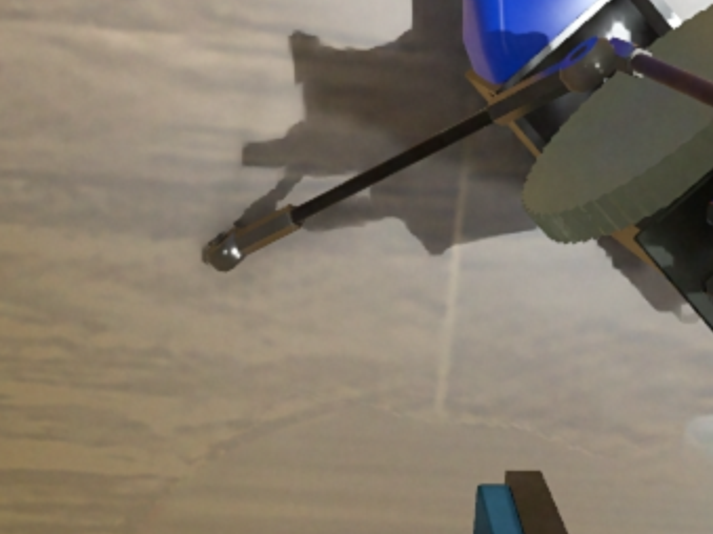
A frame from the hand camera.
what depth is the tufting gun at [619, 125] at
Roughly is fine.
0.42 meters
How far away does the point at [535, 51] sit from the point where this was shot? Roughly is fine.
0.45 meters
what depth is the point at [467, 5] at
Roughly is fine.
0.46 meters
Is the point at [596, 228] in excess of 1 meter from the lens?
Nope
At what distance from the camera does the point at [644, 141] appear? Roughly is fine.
0.39 meters
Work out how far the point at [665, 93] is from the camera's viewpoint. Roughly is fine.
0.41 meters
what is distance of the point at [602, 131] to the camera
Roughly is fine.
0.42 meters
